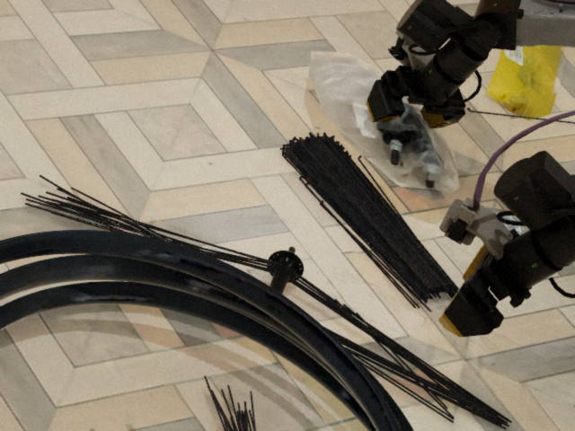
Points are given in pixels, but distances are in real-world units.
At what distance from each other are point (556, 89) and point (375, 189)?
551 mm

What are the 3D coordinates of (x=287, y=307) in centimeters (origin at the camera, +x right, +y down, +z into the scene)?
(-0.1, 11.3, 273.4)

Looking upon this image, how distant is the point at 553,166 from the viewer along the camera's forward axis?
2434 mm

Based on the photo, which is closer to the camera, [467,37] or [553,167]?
[553,167]

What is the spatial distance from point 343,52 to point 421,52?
0.727 feet

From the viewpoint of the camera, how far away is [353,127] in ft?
10.561

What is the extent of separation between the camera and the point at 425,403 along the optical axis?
2.878 metres

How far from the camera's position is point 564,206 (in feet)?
7.999

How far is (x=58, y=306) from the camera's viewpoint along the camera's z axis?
2.759 meters

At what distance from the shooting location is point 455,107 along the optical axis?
3.213 meters

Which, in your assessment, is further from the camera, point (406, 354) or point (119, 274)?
point (406, 354)

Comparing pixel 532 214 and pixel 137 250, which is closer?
pixel 532 214

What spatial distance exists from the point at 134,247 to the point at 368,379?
0.330 meters

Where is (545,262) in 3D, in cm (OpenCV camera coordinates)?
(28.9, 5.3, 248.0)

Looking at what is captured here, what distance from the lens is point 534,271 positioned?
248.7 cm

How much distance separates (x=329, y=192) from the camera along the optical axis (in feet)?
10.361

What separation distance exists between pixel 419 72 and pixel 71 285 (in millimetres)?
695

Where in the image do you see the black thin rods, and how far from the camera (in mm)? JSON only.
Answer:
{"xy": [246, 420], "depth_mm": 2686}
